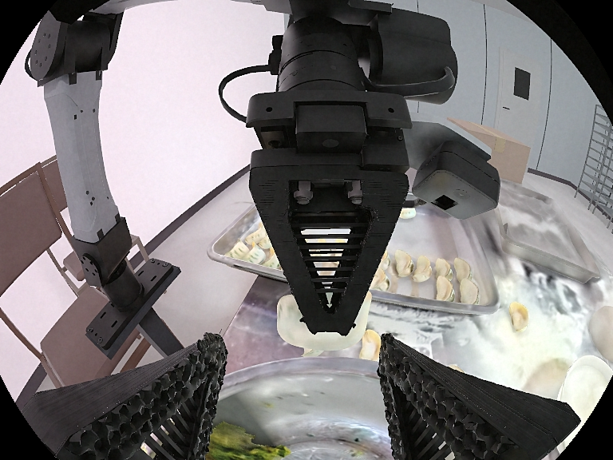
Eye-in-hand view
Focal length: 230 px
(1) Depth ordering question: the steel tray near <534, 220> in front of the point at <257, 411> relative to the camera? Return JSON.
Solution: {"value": false}
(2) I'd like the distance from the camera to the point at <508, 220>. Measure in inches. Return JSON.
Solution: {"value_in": 18.7}
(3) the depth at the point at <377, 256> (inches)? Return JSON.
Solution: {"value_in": 3.7}
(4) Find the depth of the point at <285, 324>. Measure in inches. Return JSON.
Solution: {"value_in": 4.2}
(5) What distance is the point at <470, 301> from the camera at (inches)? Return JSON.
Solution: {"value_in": 11.1}
